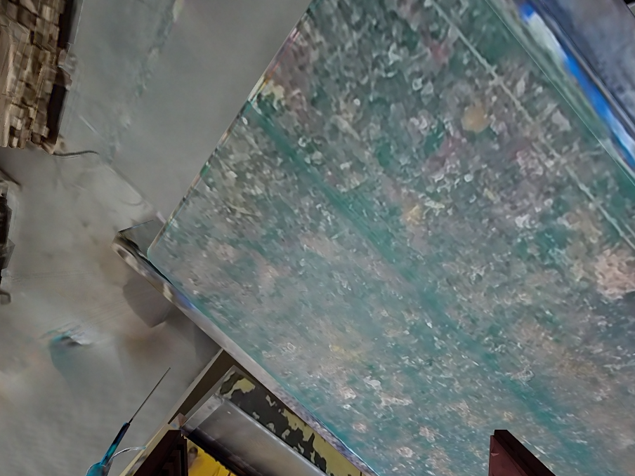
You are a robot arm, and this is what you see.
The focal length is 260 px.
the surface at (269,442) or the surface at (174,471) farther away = surface at (269,442)
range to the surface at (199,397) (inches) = 41.5
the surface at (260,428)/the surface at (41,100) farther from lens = surface at (41,100)
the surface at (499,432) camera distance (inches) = 3.1
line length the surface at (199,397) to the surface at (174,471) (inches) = 49.3
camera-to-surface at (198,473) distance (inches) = 25.6
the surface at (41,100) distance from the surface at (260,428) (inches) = 67.1
